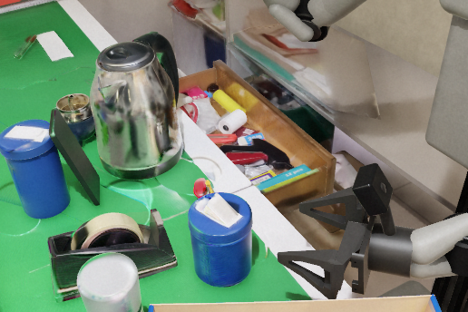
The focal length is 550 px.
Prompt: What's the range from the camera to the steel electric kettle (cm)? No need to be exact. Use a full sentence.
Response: Measured from the camera, the steel electric kettle is 93 cm away.

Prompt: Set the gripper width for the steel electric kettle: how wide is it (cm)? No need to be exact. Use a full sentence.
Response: For the steel electric kettle, the width is 15 cm.

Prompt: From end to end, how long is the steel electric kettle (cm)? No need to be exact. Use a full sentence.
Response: Based on the photo, the length of the steel electric kettle is estimated at 24 cm.

